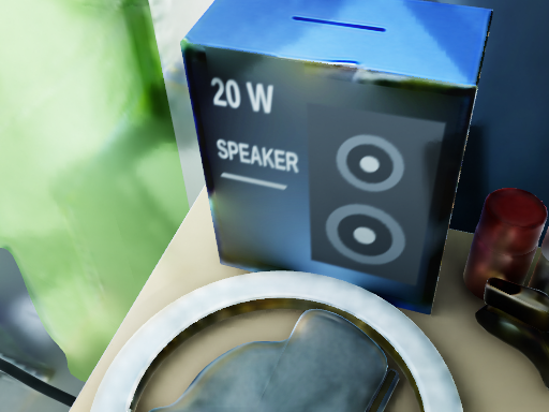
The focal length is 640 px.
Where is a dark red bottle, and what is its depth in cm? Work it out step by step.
Pixel: (514, 227)
Edge pixels: (474, 235), (534, 255)
Size in pixels = √((534 - 474)² + (255 - 235)²) = 63 px
Actual size ≈ 4.5 cm
Depth = focal length × actual size / size in pixels = 640 × 4.5 / 63 = 45.7 cm
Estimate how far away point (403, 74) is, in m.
0.371
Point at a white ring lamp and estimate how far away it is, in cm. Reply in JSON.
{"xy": [137, 357], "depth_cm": 46.1}
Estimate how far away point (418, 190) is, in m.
0.424
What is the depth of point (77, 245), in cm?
90.1
